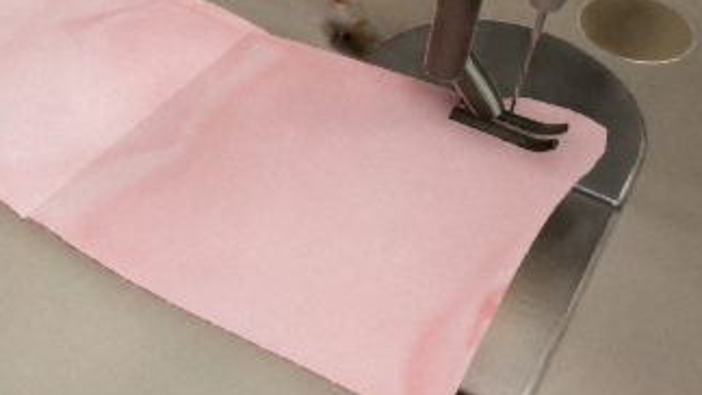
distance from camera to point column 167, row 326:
15.7cm
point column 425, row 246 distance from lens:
17.2cm
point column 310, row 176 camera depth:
17.9cm
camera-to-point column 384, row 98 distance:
19.9cm
